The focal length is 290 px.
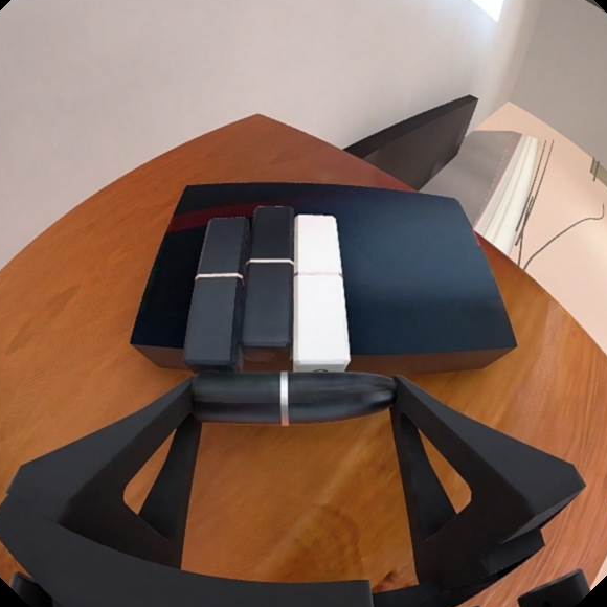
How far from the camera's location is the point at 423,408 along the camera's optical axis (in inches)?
3.06

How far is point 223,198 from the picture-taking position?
17.2 centimetres

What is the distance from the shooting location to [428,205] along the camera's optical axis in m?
0.177

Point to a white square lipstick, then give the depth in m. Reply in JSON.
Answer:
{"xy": [313, 300], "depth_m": 0.111}

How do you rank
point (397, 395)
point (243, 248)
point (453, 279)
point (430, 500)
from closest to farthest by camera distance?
point (430, 500) → point (397, 395) → point (243, 248) → point (453, 279)

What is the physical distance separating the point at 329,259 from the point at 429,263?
6.7 cm

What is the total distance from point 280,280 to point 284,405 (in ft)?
0.164

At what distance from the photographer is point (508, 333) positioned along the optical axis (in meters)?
0.129

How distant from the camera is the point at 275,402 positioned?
0.092m

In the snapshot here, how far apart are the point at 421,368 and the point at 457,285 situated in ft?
0.166

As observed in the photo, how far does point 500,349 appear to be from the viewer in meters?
0.125

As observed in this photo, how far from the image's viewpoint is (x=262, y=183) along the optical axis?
0.591ft

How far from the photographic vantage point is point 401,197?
179 millimetres

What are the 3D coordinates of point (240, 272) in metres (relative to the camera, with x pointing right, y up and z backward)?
(-0.027, 0.013, -0.118)

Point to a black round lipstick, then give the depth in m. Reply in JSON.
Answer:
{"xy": [252, 401], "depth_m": 0.092}

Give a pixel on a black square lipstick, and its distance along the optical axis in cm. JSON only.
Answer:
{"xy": [267, 242], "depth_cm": 12.7}

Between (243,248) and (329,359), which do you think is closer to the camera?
(329,359)

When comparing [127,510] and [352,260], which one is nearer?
[127,510]

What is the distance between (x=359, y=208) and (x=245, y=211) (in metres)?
0.071

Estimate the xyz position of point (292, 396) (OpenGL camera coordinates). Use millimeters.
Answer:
(-4, -31, -93)
